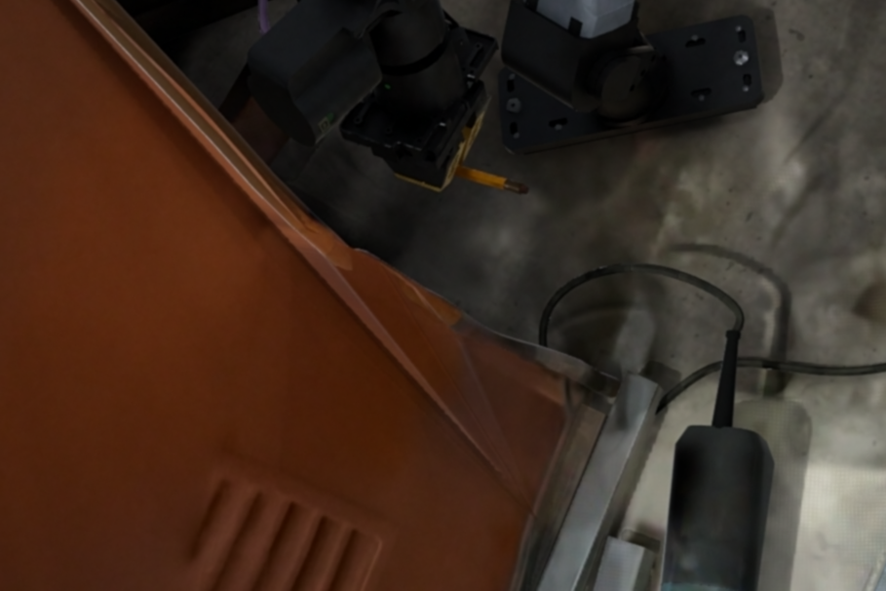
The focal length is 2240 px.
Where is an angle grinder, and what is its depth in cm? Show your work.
Pixel: (732, 502)
Edges: (673, 457), (773, 468)
Size in the image = √((773 − 673)² + (468 − 457)²) = 101 px
Physical size ≈ 6.8 cm
Distance = focal length × physical size / size in the image = 2240 × 6.8 / 101 = 150.8 cm
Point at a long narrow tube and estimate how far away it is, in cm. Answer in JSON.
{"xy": [569, 549], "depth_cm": 153.0}
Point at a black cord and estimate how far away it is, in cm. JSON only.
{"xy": [871, 371], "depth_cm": 152.1}
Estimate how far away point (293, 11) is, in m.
1.321
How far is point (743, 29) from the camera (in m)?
1.632
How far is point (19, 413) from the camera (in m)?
1.196
